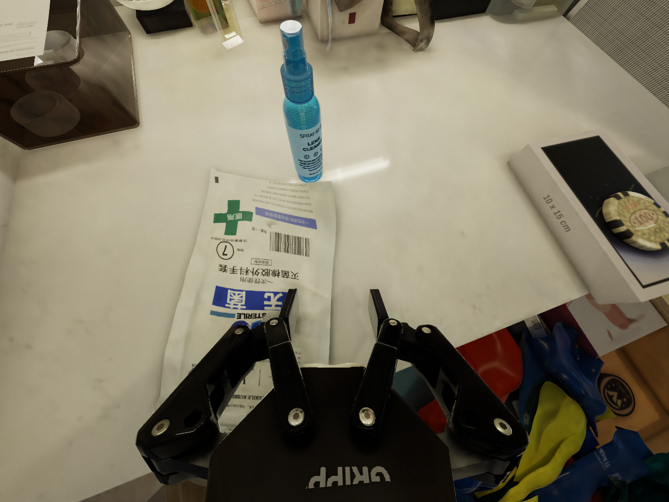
which is deeper point (308,355) or point (522,39)
Reply in plain English.
Point (522,39) is more distant.
distance from camera to the blue spray bottle at (304,134)? Reply in plain English.
The blue spray bottle at (304,134) sits about 16.9 cm away.
Determine whether the white box at (611,275) is positioned at a distance of less than 11 cm from the camera. (yes/no)
no
Compute the depth of point (385,90) in camera coordinates. Reply in plain English.
Somewhere near 28.4 cm.
Point (245,180) — depth? Reply in plain English.
It's 22.5 cm away.
